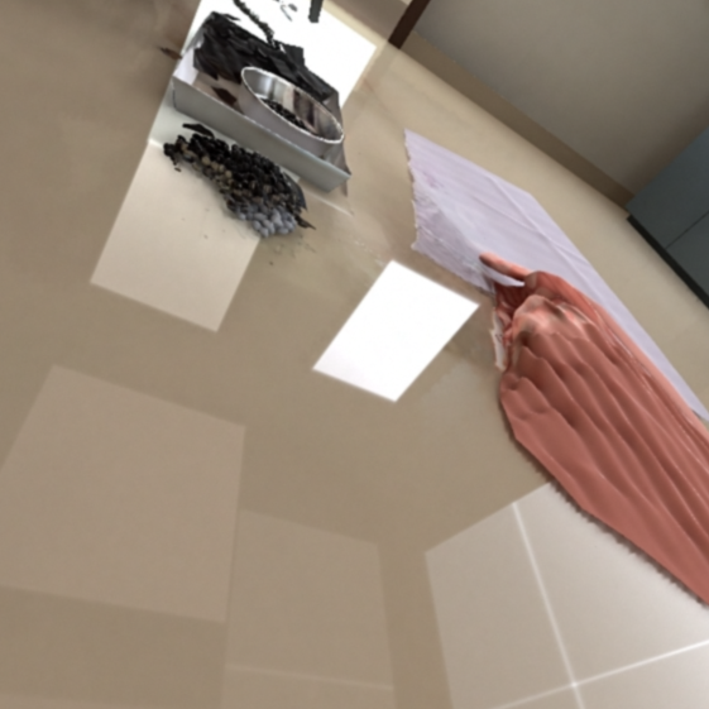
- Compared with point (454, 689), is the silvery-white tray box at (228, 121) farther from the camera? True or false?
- true
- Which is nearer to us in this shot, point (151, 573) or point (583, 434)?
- point (151, 573)
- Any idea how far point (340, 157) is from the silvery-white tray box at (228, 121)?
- about 21.7 cm
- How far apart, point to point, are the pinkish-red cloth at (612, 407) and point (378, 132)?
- about 89.7 cm
